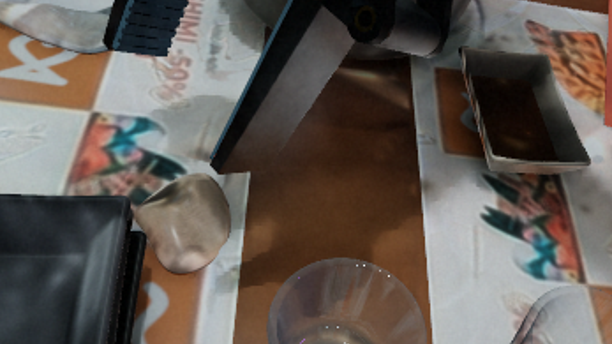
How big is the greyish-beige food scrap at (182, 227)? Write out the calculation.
Real size ~ 4.0 cm
Edge pixels: (151, 246), (227, 201)
Size in pixels = sqrt((227 - 151)**2 + (246 - 201)**2) = 88 px
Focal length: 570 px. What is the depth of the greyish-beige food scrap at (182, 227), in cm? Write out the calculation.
Depth = focal length * real size / size in pixels = 570 * 4.0 / 88 = 25.9 cm
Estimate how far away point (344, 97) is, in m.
0.326
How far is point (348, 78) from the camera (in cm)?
33.6
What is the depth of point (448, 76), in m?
0.352
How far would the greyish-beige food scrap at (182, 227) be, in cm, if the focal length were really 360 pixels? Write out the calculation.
Depth = focal length * real size / size in pixels = 360 * 4.0 / 88 = 16.4 cm
